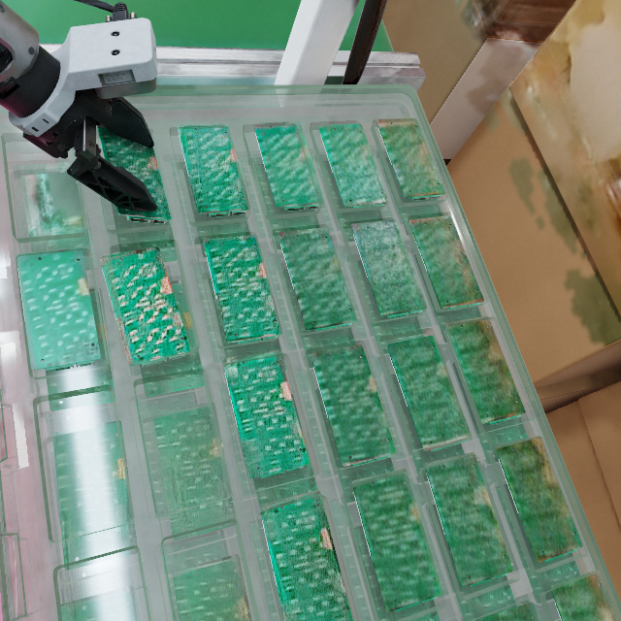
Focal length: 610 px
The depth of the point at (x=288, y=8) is 76 centimetres.
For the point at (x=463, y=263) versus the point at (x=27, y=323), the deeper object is the point at (x=463, y=263).
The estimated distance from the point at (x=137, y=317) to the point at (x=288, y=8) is 49 centimetres.
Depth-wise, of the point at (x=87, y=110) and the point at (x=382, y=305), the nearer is the point at (x=87, y=110).
